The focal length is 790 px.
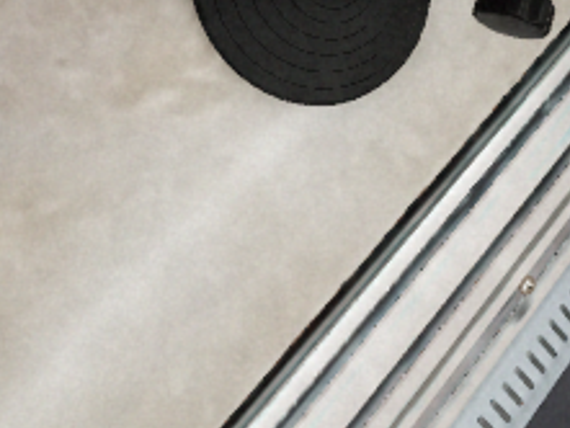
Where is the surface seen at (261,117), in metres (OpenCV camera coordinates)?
(-0.010, -0.042, 0.339)

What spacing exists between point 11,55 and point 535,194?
0.271m

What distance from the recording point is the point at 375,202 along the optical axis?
369 mm

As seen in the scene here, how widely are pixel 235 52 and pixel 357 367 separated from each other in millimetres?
156

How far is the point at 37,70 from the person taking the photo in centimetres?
29.9

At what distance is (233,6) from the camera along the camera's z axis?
12.61 inches

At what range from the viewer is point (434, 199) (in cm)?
38.8

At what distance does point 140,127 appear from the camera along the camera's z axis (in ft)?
1.044

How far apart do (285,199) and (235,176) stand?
25 mm

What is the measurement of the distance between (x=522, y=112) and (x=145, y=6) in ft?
0.664

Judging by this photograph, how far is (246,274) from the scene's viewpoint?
34.6 centimetres

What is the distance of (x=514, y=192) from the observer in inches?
15.91

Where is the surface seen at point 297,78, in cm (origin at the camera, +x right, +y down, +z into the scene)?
(0.6, -5.8, 33.6)

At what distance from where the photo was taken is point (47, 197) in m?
0.307

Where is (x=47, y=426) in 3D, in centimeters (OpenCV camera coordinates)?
(-8.8, 7.9, 31.9)

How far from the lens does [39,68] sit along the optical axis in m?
0.299
